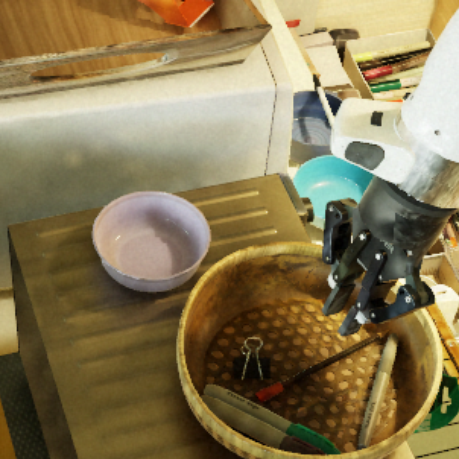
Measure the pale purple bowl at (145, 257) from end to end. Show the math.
Real span: about 11.7 cm
Endpoints: (93, 241), (211, 241)
Apparent span = 211 - 93 = 118 px
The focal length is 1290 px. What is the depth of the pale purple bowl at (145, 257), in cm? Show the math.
Depth = focal length * real span / apparent span = 1290 * 11.7 / 118 = 127.9 cm
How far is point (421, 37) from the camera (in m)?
2.188
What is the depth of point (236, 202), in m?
1.374
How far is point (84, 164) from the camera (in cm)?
144.0
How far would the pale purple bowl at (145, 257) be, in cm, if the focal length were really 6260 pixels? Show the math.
Depth = focal length * real span / apparent span = 6260 * 11.7 / 118 = 620.7 cm
